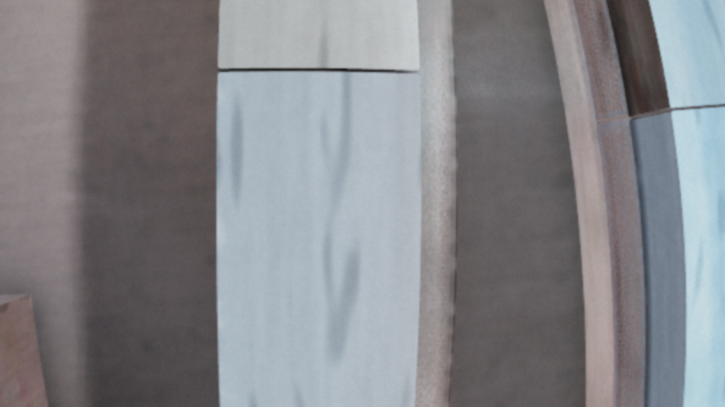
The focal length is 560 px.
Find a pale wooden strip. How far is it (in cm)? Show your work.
Position in the image: (342, 312)
Edges: (218, 375), (416, 375)
Size in pixels = 416 − 218 = 198 px
True size ≈ 4.3 cm
Distance from the camera = focal length × true size ÷ size in pixels = 560 × 4.3 ÷ 198 = 12.2 cm
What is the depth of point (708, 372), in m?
0.12
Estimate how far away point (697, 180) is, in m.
0.12
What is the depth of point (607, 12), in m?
0.14
